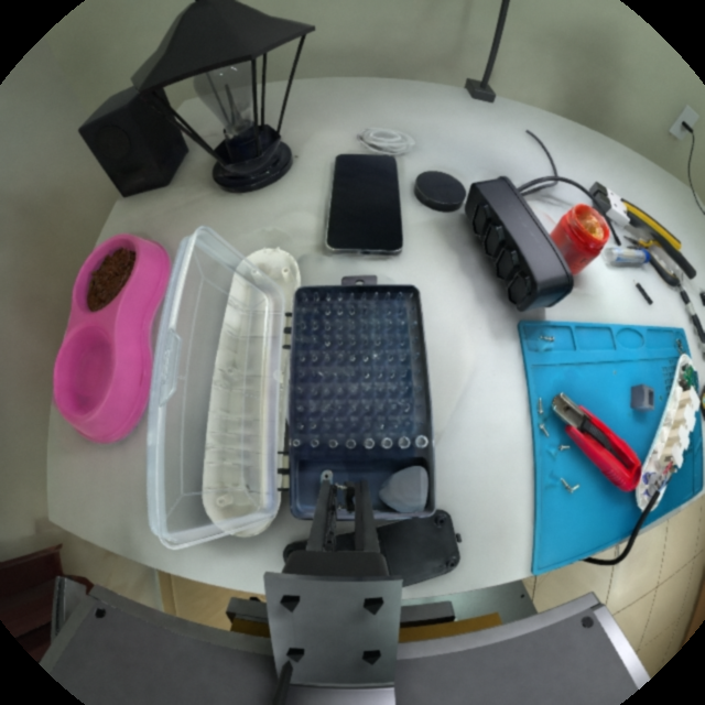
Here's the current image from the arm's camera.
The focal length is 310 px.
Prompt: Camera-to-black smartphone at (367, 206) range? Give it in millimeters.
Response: Approximately 277 millimetres

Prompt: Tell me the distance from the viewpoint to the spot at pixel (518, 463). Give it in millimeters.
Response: Approximately 213 millimetres

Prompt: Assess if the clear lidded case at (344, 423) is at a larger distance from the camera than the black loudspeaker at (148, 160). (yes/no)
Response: No

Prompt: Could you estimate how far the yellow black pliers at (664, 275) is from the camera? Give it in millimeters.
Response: Approximately 267 millimetres

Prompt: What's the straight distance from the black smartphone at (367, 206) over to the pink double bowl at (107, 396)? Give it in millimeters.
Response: Approximately 292 millimetres

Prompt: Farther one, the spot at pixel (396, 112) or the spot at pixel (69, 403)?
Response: The spot at pixel (396, 112)

